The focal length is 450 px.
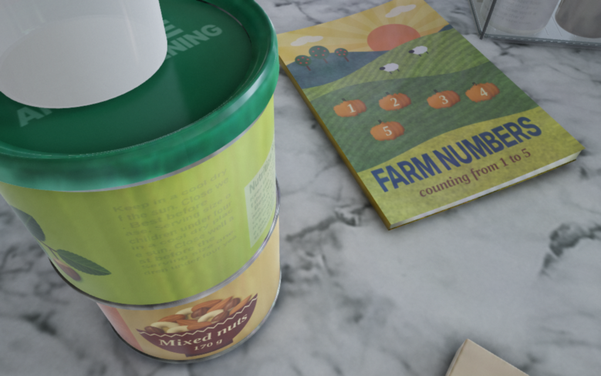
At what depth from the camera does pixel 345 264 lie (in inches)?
9.02

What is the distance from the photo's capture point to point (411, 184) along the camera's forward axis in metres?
0.255

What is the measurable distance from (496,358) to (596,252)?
9.9 centimetres

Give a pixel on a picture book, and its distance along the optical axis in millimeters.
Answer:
(401, 109), 295 millimeters

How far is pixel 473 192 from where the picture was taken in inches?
9.89

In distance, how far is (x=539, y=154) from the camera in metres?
0.265

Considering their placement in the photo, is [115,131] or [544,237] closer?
[115,131]

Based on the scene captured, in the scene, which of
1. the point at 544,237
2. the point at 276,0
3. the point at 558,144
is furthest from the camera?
the point at 276,0

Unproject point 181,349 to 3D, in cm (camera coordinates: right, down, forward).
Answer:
(-4.8, 6.5, 18.4)

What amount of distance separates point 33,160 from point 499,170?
238 millimetres

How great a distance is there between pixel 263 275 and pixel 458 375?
0.087 m

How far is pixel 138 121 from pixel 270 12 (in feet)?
1.017

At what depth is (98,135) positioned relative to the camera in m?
0.103

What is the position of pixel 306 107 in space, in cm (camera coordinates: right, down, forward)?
(0.4, -5.5, 30.7)

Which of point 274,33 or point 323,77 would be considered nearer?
point 274,33

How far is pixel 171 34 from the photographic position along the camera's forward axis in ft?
0.429

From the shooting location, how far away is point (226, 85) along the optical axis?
0.378 feet

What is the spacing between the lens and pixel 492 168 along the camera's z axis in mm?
261
